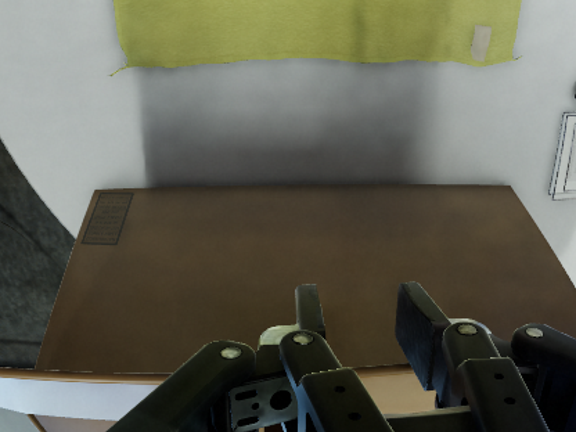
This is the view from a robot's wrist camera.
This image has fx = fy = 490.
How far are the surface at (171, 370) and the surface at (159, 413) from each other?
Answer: approximately 0.258 m
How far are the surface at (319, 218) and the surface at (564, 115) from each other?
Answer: approximately 0.288 m
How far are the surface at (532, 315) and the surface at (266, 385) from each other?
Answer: approximately 0.338 m
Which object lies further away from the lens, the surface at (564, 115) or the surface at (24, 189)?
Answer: the surface at (24, 189)
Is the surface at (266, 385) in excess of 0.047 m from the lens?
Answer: yes
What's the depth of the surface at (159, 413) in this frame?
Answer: approximately 0.089 m
